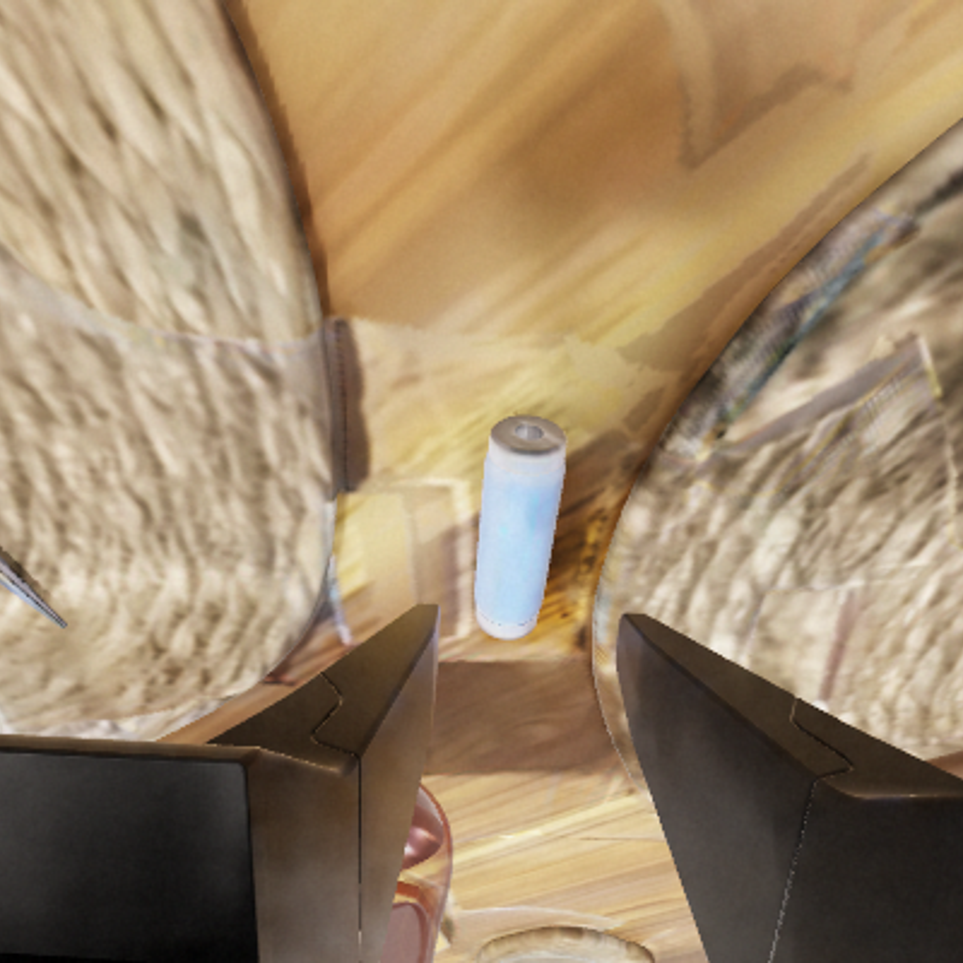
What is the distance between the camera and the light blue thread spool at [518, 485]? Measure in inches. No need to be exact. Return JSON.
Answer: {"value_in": 5}
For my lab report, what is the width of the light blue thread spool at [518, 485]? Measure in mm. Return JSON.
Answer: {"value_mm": 16}
